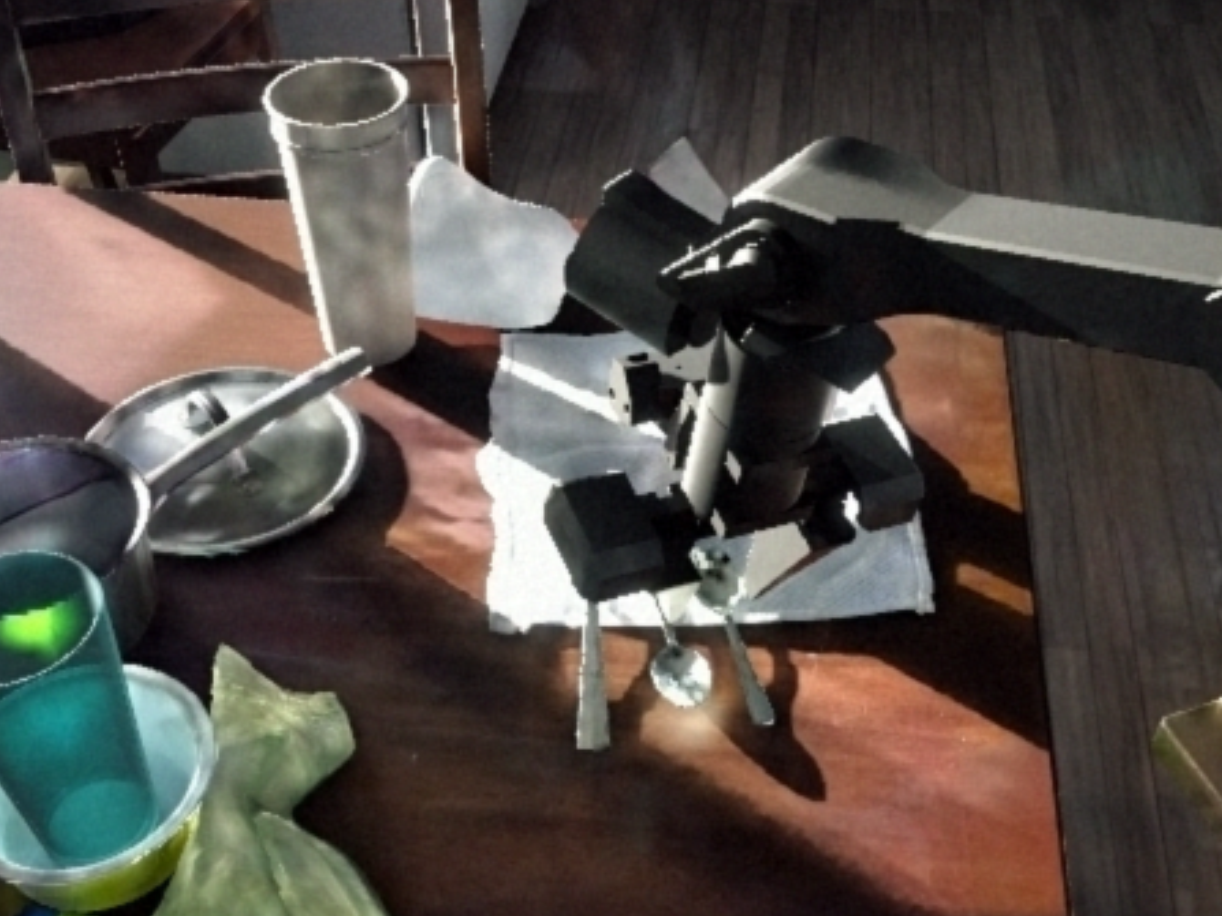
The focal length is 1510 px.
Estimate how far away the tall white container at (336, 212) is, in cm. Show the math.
True size ≈ 7.6 cm
Edge pixels: (295, 214), (409, 211)
Size in pixels = √((409 − 295)² + (214 − 211)²) = 114 px
Depth = focal length × true size / size in pixels = 1510 × 7.6 / 114 = 100.7 cm
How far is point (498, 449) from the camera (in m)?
1.033
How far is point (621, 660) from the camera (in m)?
0.901
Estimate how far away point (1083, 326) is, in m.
0.540
